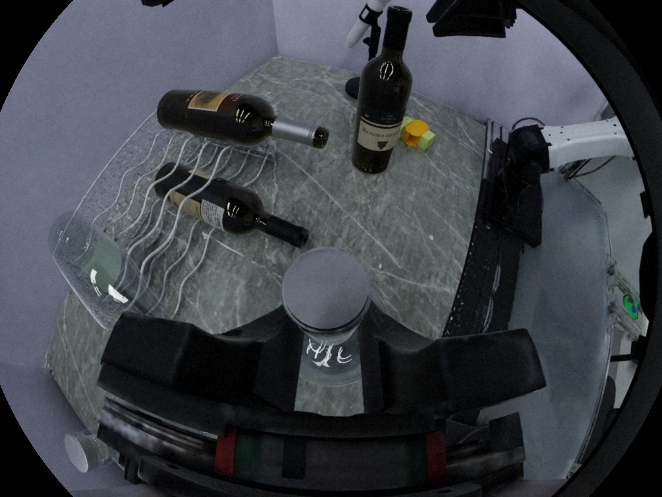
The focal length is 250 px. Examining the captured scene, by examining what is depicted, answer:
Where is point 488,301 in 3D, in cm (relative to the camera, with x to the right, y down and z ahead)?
(26.5, 9.0, 35.0)

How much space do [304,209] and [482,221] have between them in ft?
1.094

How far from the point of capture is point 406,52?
0.507 m

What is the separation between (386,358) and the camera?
69 mm

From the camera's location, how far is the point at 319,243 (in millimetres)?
386

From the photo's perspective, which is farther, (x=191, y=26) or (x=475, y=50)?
(x=475, y=50)

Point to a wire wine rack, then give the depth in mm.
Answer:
(163, 245), 264 mm

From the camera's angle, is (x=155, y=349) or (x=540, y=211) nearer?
(x=155, y=349)

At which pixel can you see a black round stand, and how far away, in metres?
(373,24), 0.375 metres

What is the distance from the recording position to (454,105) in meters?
0.584

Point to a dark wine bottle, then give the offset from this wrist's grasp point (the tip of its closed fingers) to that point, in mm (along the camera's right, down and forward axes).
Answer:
(232, 207), offset (-135, -80, 173)

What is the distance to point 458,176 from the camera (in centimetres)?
44.9

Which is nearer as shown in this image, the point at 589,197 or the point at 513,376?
the point at 513,376

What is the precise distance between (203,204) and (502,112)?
30.66 inches

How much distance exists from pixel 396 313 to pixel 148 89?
2.208 feet

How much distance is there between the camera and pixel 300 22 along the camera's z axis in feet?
1.718

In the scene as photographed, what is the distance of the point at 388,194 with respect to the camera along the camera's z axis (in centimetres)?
42.5

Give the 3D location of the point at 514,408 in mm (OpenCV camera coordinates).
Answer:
(315, 274, 277)

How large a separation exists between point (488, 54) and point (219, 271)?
0.780m

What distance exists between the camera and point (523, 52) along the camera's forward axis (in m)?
0.332
